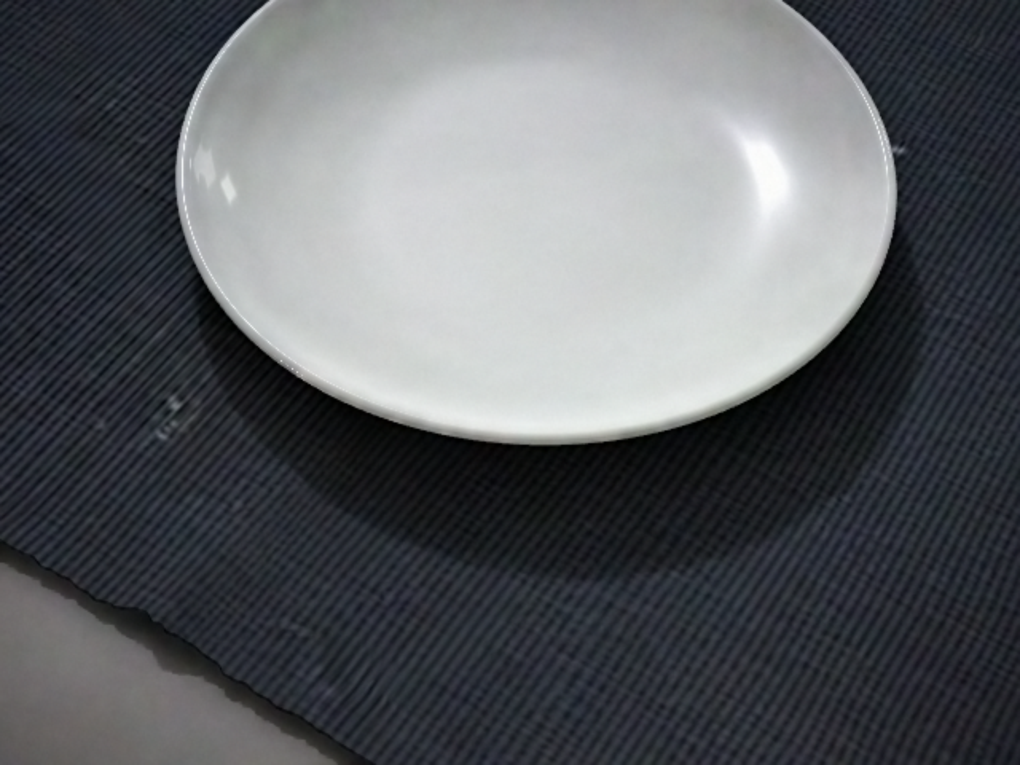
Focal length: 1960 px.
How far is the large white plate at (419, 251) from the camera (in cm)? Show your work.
Real size ≈ 19.0 cm
Edges: (180, 222), (894, 222)
Apparent size = 894 − 180 = 714 px
Depth = focal length × real size ÷ apparent size = 1960 × 19.0 ÷ 714 = 52.2 cm
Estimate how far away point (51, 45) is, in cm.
58.6
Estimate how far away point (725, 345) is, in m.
0.508
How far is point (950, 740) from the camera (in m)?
0.455
